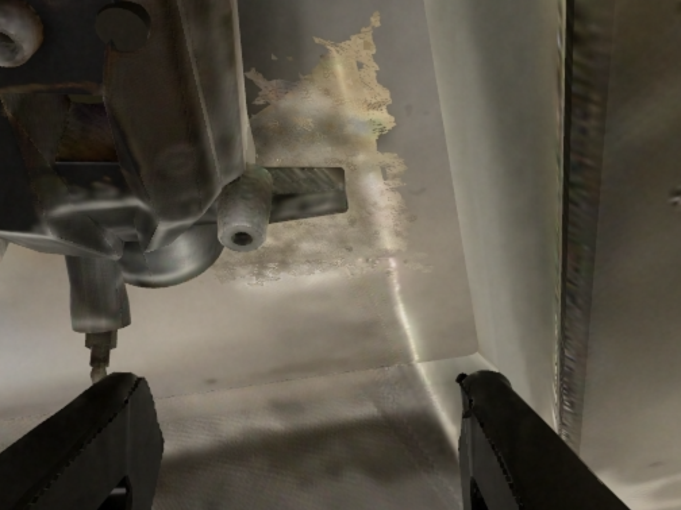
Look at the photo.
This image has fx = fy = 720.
As for point (3, 354) and point (441, 234), the farther away is point (3, 354).
The camera's distance to point (214, 348) comes out to 40.5 centimeters.
Looking through the camera, point (623, 100) is about 7.5 centimeters away.
Point (387, 347) has a depth from the camera of 41.1 centimeters.
Point (387, 347) lies at a distance from point (3, 354) of about 21.1 centimeters.
